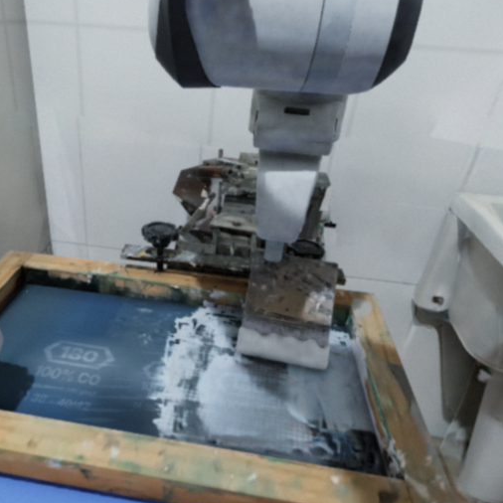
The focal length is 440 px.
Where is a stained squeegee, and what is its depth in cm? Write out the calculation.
Pixel: (287, 285)
Endpoints: (280, 361), (298, 256)
Size in pixels = √((298 − 280)² + (361 − 256)²) = 107 px
Real size ≈ 12.0 cm
Depth = focal length × real size / size in pixels = 440 × 12.0 / 107 = 49.3 cm
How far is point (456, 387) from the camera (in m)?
1.358
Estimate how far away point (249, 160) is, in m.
0.834
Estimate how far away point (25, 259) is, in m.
0.584
